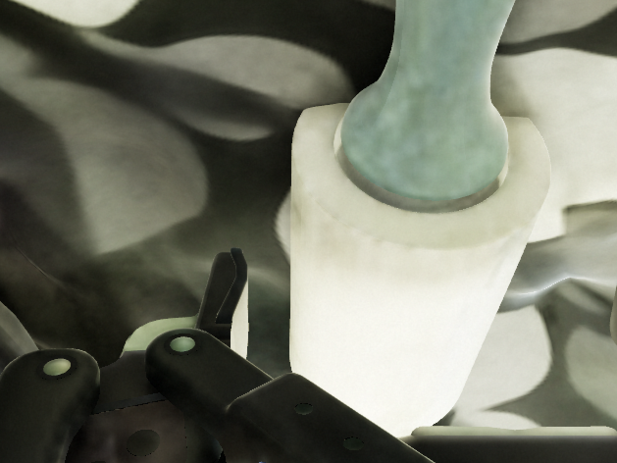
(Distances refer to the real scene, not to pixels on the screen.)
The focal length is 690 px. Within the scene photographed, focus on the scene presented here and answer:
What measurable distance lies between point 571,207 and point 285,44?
97 mm

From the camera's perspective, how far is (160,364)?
0.108m

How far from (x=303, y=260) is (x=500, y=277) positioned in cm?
4.9

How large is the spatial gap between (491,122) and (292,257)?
67 mm

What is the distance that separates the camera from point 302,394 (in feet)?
0.307

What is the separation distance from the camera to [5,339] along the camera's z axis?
172 mm

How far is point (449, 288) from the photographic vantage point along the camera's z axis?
0.159 meters

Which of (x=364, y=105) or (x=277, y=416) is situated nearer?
(x=277, y=416)

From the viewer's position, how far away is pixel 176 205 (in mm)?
205

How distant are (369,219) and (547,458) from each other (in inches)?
2.71

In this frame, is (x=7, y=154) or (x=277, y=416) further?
(x=7, y=154)

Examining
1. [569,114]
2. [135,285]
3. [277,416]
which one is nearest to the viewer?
[277,416]

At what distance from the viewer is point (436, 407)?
0.215 m

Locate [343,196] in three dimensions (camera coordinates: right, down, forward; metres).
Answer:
(0.008, -0.008, 0.155)

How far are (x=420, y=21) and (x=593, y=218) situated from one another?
0.102 metres

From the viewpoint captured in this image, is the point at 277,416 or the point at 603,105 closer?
the point at 277,416

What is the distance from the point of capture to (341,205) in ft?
0.502

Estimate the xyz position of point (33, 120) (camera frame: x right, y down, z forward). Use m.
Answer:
(-0.069, -0.028, 0.171)

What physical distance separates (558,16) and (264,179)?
3.45 inches

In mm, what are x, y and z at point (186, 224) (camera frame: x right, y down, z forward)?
(-37, -2, 209)

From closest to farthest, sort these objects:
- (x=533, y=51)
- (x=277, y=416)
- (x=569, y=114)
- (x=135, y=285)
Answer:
(x=277, y=416)
(x=533, y=51)
(x=569, y=114)
(x=135, y=285)

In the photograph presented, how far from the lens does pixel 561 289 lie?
0.883 ft

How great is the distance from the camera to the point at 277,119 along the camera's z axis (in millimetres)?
174
